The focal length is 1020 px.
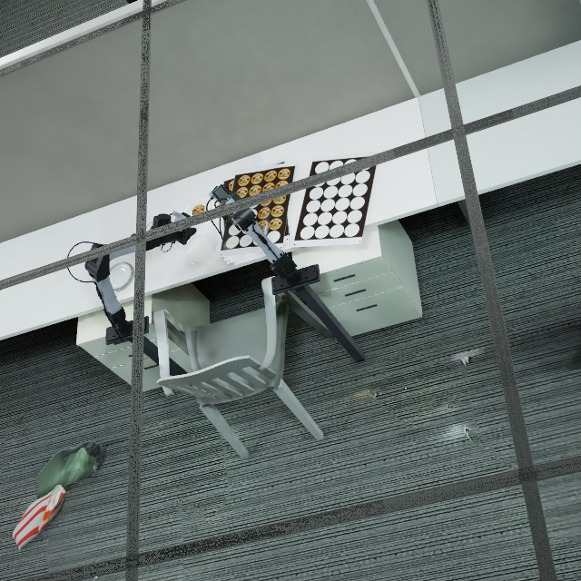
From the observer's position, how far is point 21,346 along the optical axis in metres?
5.72

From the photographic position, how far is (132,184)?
4.77 m

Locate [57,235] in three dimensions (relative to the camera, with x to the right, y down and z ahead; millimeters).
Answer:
(-1127, -266, 4931)

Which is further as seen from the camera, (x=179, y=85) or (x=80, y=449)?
(x=80, y=449)

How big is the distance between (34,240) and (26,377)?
0.96 m

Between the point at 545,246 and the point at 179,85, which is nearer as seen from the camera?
the point at 179,85

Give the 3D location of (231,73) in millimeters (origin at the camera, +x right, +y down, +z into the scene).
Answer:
(-242, -896, 4215)

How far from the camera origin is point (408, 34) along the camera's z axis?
161.01 inches

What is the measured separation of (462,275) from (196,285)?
1456mm

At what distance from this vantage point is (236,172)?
4.62m

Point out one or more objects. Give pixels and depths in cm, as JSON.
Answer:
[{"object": "green bag", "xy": [63, 471], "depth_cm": 503.7}, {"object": "grey plastic chair", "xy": [221, 359], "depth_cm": 451.8}, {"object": "clear plastic container lid", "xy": [197, 253], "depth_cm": 446.9}]

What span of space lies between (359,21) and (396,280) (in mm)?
1094

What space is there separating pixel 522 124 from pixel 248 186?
1.23m

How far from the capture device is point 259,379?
4.27m

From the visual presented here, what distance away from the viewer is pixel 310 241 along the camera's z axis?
167.16 inches

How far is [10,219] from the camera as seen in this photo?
492.9cm

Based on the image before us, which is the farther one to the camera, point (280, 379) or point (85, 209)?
point (85, 209)

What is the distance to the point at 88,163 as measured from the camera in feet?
15.18
